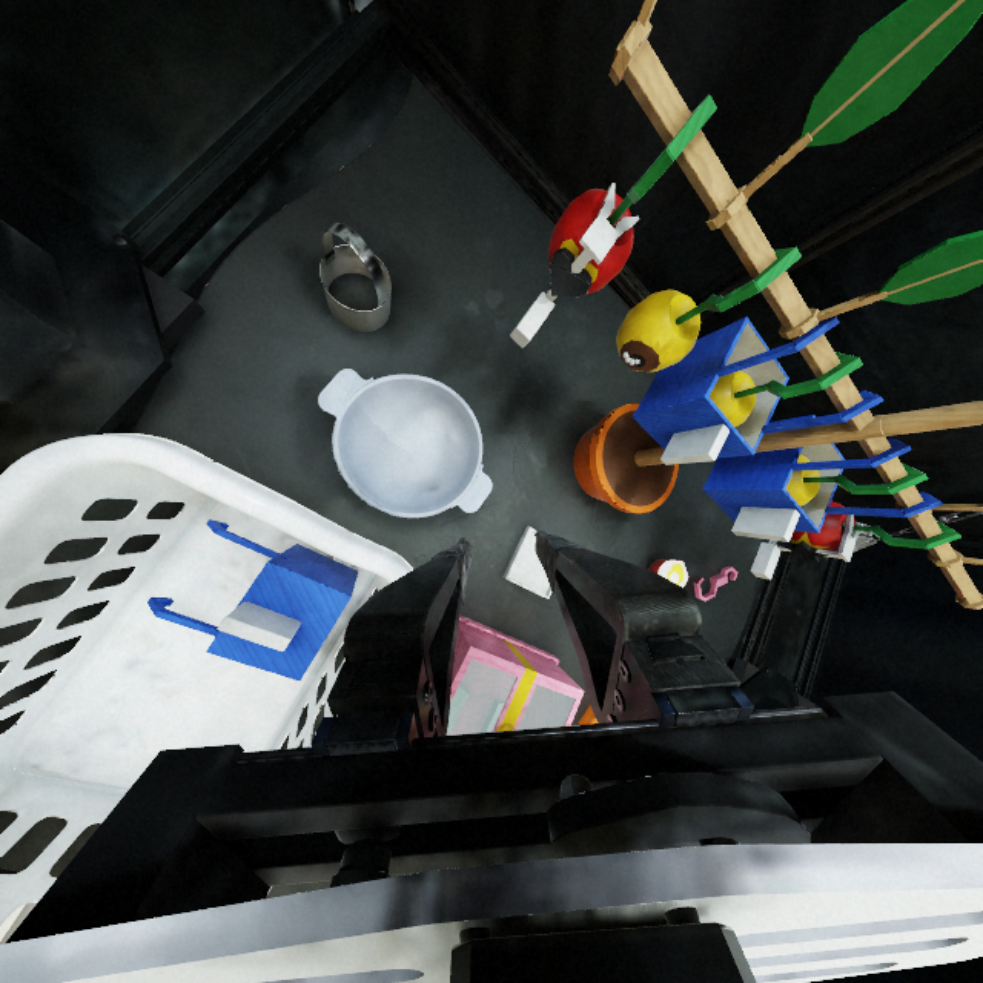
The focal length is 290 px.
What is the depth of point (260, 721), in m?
0.243
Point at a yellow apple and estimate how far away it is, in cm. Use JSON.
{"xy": [671, 335], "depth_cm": 17.6}
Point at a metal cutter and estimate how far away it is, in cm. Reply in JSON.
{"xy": [340, 264], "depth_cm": 25.9}
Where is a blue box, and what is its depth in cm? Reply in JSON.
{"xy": [685, 426], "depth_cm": 21.2}
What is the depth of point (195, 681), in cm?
22.7
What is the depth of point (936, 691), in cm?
44.0
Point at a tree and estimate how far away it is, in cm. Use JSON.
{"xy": [923, 45], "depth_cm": 8.2}
